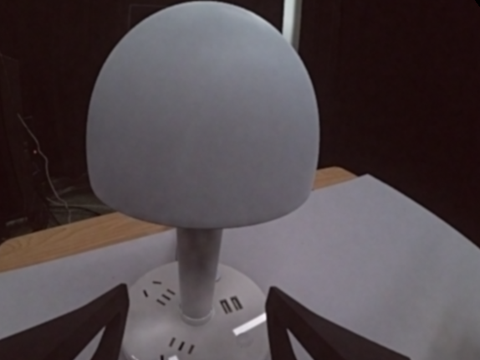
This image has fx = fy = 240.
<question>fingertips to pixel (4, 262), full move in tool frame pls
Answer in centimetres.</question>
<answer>left: 26.2, down: 6.7, forward: 9.7</answer>
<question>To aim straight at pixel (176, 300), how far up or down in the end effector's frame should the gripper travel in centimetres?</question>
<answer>down: 4.3</answer>
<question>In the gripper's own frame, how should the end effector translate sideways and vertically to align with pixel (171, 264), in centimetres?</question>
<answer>left: 2.6, down: 3.6</answer>
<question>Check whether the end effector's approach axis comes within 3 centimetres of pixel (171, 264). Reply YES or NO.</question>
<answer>NO.</answer>
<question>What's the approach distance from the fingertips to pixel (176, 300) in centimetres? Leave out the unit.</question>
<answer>4.1</answer>
